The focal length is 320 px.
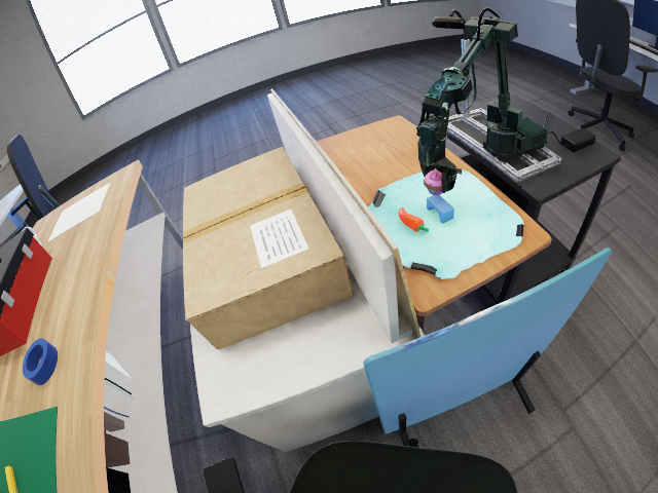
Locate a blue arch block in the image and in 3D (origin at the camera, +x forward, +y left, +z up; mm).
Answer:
(440, 206), at (623, -224, 80)

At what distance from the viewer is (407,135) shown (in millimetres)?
897

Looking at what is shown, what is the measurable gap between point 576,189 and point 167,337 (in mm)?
2421

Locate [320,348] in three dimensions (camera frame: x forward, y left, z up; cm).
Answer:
(62.6, 1.7, -20.4)

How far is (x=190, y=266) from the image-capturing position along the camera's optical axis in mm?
665

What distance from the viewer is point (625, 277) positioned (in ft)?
3.576

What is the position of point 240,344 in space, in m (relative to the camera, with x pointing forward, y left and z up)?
(0.667, 0.194, -0.214)

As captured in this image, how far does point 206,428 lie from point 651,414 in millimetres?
1778

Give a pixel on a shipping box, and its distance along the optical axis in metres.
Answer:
[252,250], 0.659 metres

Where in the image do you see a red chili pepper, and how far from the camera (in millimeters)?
[411,219], 619 millimeters

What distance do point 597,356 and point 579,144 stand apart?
82.5cm

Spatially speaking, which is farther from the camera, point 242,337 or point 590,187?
point 590,187

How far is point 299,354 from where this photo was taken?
0.625m

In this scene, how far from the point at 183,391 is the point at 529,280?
1497 mm

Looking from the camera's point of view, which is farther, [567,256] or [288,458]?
[567,256]

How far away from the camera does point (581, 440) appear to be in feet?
2.451

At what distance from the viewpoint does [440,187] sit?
0.587 meters

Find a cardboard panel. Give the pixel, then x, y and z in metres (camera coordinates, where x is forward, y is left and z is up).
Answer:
[407, 298], at (0.489, -0.122, -0.081)

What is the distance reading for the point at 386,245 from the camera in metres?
0.433

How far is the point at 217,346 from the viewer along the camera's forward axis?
65.4 cm

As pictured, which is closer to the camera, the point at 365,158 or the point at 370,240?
the point at 370,240
